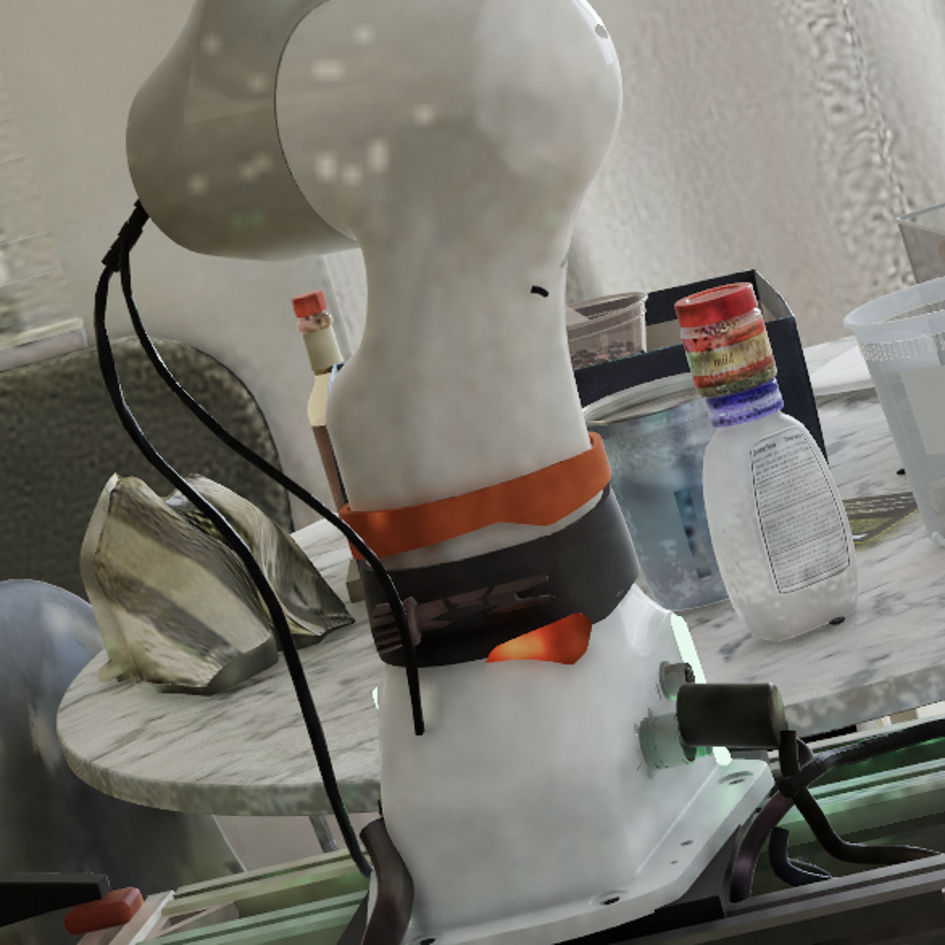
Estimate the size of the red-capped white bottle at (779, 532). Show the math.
Actual span ≈ 11.7 cm
Opposite edges: (748, 422), (808, 630)
Span in the image = √((808 − 748)² + (630 − 422)²) = 216 px
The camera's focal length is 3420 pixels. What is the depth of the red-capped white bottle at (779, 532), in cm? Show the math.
Depth = focal length × actual span / span in the image = 3420 × 11.7 / 216 = 185.2 cm
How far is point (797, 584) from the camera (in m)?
1.836
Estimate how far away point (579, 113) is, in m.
1.413
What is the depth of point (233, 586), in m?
2.146
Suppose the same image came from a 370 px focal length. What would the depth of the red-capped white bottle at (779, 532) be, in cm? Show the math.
Depth = focal length × actual span / span in the image = 370 × 11.7 / 216 = 20.0 cm
